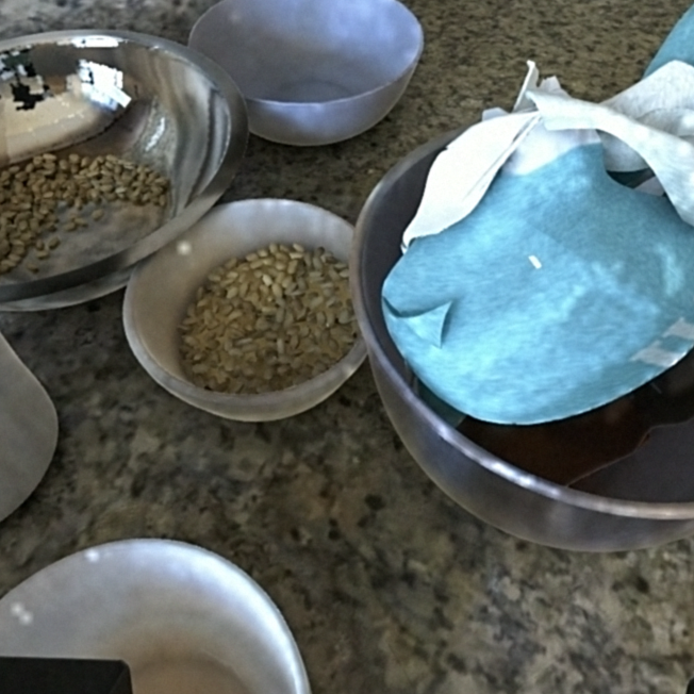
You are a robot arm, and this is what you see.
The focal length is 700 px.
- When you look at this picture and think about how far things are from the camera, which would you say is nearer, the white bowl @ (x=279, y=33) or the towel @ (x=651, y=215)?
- the towel
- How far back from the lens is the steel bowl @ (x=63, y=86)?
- 19.1 inches
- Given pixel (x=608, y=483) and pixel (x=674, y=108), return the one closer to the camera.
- pixel (x=674, y=108)
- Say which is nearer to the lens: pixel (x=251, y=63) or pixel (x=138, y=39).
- pixel (x=138, y=39)
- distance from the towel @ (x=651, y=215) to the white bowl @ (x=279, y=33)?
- 16.5 inches
